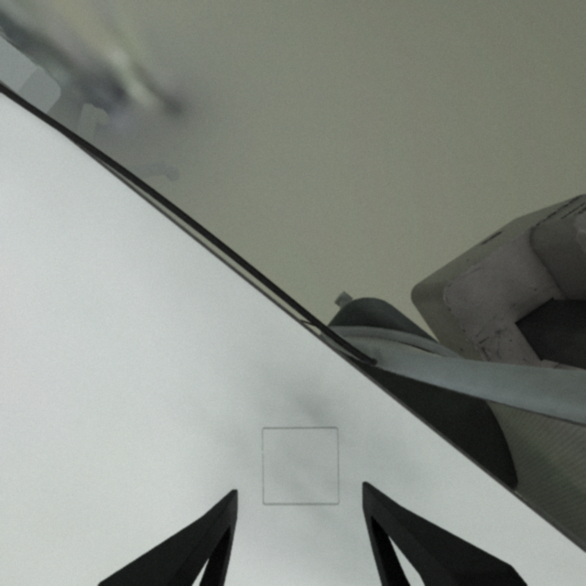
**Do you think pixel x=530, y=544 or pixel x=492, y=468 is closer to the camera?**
pixel x=530, y=544

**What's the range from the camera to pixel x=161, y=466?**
~16.5 centimeters

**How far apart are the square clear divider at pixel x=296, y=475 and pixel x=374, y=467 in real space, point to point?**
~5.2 centimeters

